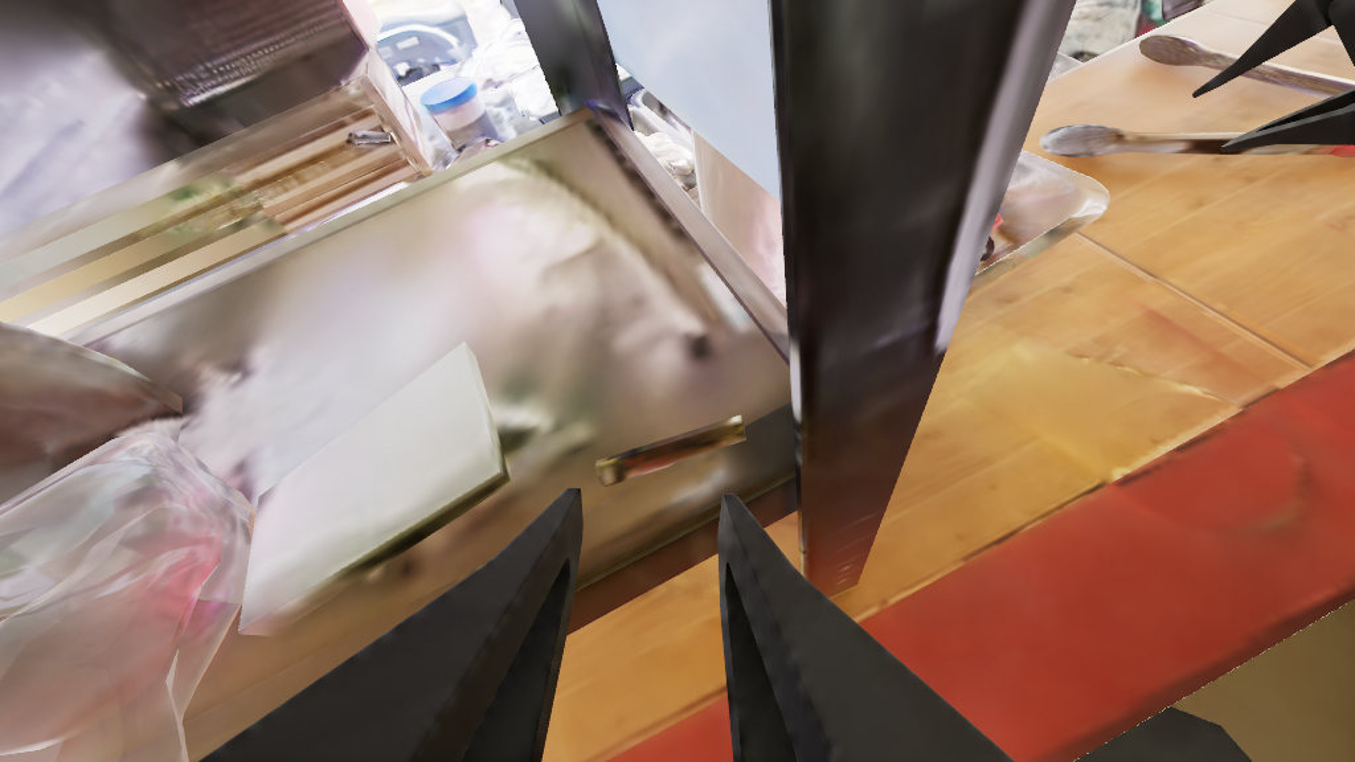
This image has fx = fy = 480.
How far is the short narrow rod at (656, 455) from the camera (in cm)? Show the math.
Physical span ≈ 5.0 cm
Edges: (596, 475), (743, 428)
Apparent span = √((743 − 596)² + (475 − 428)²) = 154 px
Distance from the camera = focal length × physical span ÷ apparent span = 480 × 5.0 ÷ 154 = 15.6 cm
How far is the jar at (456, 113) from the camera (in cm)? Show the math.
Physical span ≈ 13.7 cm
Edges: (443, 82), (470, 144)
Apparent span = √((470 − 443)² + (144 − 82)²) = 68 px
Distance from the camera = focal length × physical span ÷ apparent span = 480 × 13.7 ÷ 68 = 96.7 cm
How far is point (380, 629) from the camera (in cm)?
14.6
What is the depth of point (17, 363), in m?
0.174
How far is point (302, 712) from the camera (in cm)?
4.5
